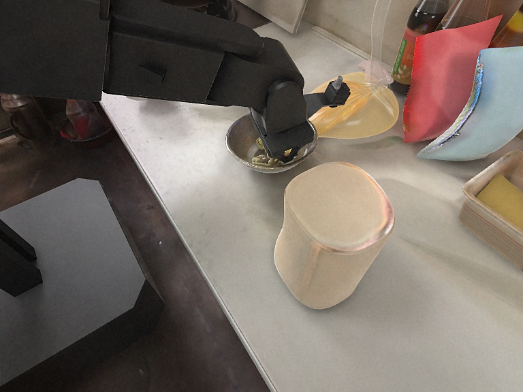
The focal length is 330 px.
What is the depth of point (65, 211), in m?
1.150
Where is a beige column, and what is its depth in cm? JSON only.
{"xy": [302, 261], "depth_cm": 33.8}
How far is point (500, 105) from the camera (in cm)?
43.4
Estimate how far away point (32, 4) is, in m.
0.212
